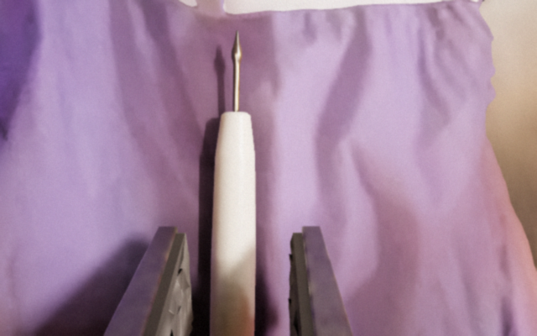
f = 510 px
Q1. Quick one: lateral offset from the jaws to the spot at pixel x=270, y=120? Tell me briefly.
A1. For the spot at pixel x=270, y=120: 7 mm right.

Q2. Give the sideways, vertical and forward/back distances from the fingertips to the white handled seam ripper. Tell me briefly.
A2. 3 mm left, 10 mm up and 8 mm forward, gripper frame.

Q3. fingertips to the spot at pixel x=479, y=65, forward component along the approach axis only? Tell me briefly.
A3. 66 mm ahead.

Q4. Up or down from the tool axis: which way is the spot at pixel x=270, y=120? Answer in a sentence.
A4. For pointing at the spot at pixel x=270, y=120, the required vertical shift in the gripper's own frame is up.

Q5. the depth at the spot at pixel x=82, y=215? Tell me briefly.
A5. About 115 mm.

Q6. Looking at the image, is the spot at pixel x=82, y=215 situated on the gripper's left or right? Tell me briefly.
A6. Should be left.

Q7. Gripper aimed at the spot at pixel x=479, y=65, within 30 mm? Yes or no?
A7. no

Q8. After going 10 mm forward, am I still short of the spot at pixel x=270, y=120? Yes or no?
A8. yes

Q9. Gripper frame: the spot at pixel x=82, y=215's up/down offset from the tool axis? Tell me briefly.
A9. 12 mm up in the wrist view.

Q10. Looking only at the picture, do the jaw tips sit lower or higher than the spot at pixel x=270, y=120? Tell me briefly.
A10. In the picture, the jaw tips appear lower than the spot at pixel x=270, y=120.

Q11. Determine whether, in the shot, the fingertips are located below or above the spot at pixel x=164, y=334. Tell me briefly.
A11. In the shot, the fingertips are above the spot at pixel x=164, y=334.

